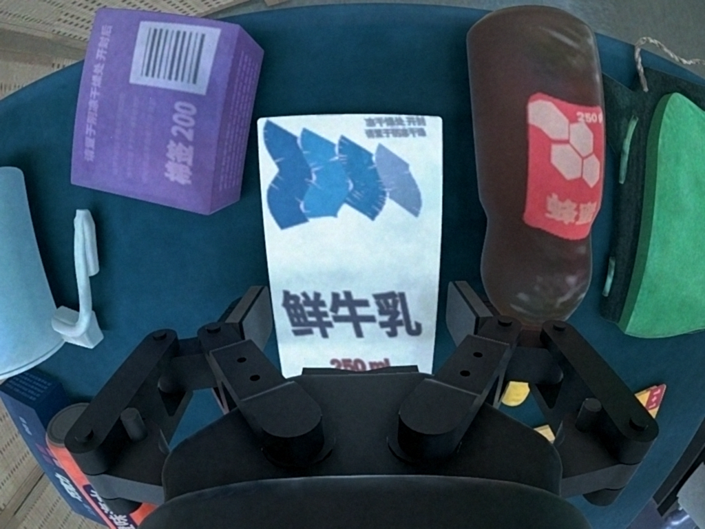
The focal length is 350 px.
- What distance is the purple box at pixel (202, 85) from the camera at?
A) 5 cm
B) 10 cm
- B
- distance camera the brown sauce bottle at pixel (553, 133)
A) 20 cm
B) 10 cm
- B
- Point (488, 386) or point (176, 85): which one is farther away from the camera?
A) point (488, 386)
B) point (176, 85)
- B
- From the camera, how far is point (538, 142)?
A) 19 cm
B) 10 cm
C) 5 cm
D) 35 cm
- B
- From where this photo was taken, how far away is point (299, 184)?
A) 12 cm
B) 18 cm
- A
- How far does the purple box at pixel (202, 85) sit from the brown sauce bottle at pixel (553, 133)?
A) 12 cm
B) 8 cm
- A
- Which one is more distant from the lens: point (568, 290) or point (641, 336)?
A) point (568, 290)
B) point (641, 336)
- B
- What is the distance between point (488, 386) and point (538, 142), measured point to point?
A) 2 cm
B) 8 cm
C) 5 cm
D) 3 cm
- B
